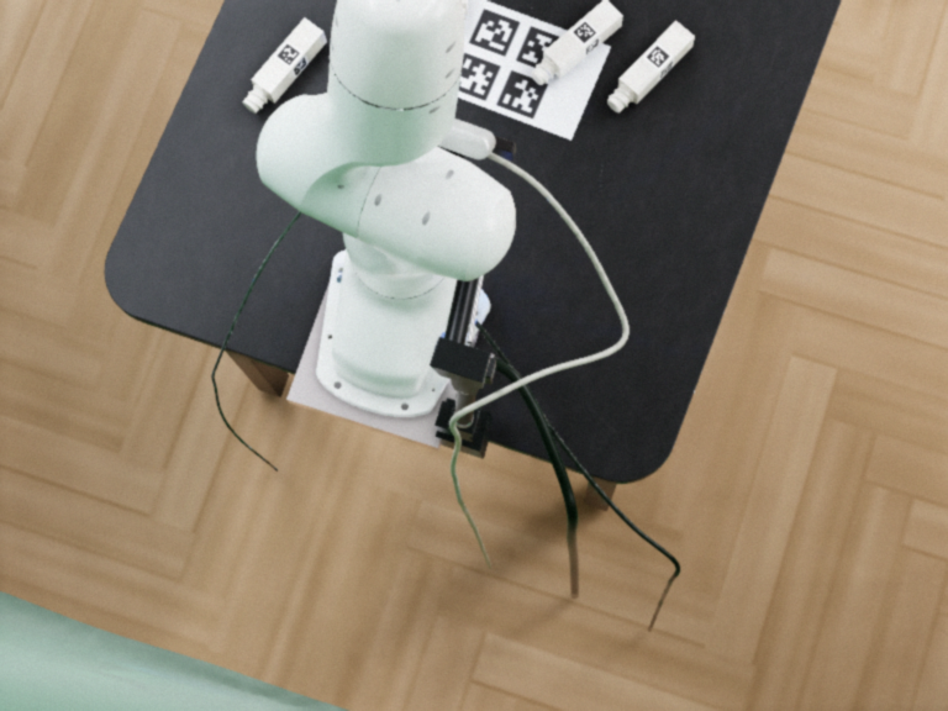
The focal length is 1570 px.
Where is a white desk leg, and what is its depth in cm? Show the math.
Pixel: (278, 79)
Edges: (248, 108), (317, 27)
Size in pixels = √((317 - 248)² + (108 - 27)²) = 106 px
Real size ≈ 12.8 cm
Depth = focal length · real size / size in pixels = 1570 · 12.8 / 106 = 189.6 cm
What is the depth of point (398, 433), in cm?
175.2
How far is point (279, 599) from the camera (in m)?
2.473
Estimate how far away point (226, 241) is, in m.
1.836
